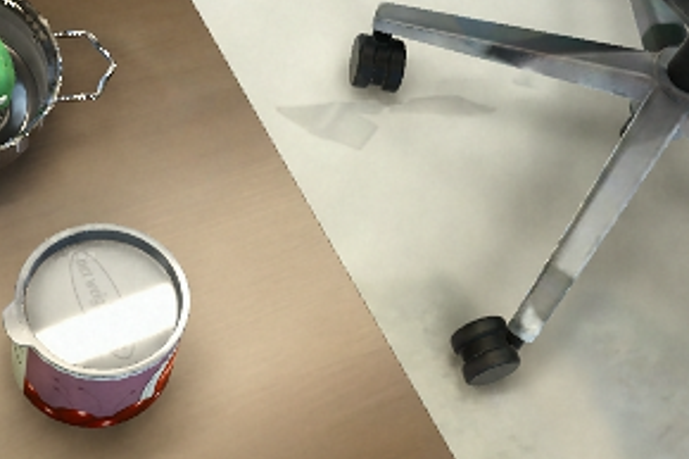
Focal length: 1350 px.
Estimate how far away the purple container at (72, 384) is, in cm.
52.6
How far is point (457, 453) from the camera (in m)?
1.37
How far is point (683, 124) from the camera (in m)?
1.49
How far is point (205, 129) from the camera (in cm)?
63.4
